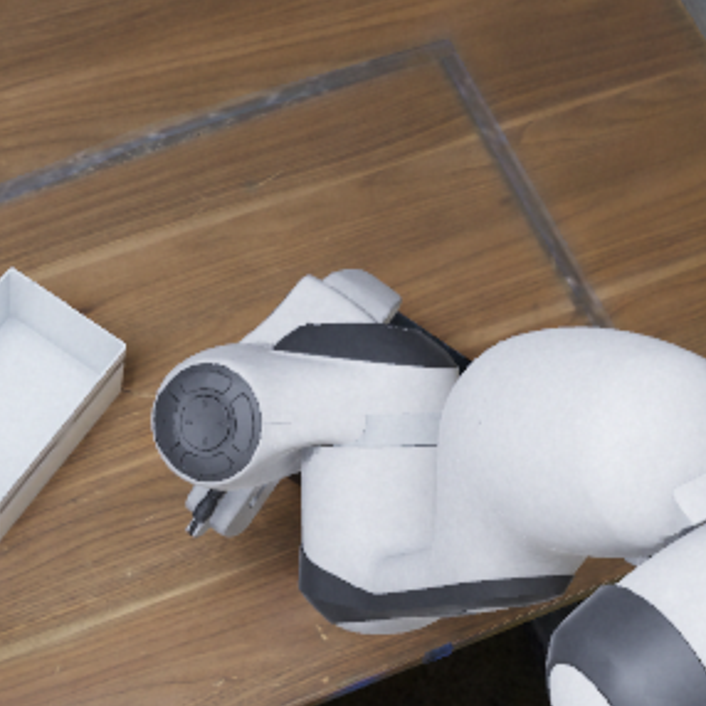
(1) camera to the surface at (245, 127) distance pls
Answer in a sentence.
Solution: The scene depth at the surface at (245, 127) is 180 cm.
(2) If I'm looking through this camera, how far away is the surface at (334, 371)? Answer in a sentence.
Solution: Looking through the camera, the surface at (334, 371) is about 126 cm away.
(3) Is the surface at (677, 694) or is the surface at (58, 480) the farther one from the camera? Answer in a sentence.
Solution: Ranking the surface at (677, 694) and the surface at (58, 480) by depth, the farther comes out as the surface at (58, 480).
